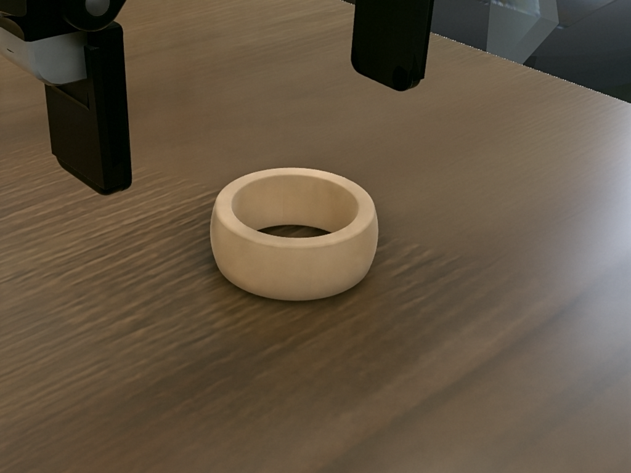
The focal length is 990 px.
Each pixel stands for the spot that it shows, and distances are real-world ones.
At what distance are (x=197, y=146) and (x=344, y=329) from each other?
4.04 inches

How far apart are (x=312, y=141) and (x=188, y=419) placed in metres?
0.134

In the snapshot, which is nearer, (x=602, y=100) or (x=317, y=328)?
(x=317, y=328)

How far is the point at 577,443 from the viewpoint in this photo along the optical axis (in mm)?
203

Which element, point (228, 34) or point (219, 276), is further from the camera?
point (228, 34)

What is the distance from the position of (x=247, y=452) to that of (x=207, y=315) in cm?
4.7

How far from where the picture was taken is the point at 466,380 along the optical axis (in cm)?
21.8

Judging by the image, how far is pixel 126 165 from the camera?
20.9 cm

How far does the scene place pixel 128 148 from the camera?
207 millimetres

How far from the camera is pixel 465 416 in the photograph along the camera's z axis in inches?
8.21

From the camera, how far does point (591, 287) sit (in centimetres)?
25.2

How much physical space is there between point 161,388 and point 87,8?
0.081 m

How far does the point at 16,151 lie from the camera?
0.303 metres

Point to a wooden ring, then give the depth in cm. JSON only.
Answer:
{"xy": [349, 215], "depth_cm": 25.9}

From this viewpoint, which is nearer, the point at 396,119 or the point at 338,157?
the point at 338,157

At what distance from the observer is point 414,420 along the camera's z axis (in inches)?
8.13

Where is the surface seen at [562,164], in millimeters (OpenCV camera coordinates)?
(77, -23, 310)

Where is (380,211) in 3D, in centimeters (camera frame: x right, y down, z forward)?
(1.8, -0.7, 28.0)
